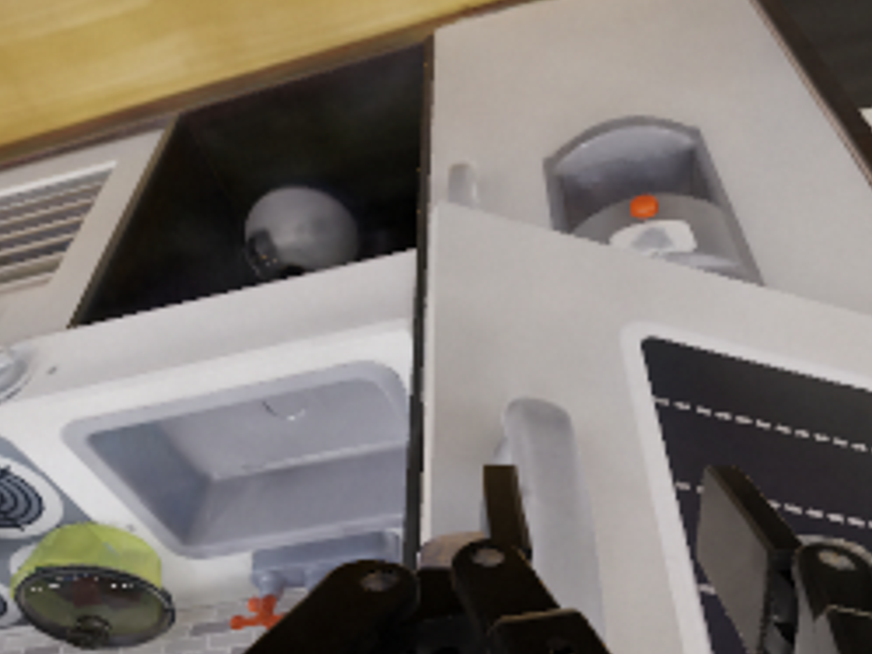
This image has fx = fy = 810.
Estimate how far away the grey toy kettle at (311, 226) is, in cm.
91.9
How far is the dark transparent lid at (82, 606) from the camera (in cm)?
60.2
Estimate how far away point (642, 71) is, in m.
0.650
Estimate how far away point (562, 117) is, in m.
0.632
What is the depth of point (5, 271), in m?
0.773
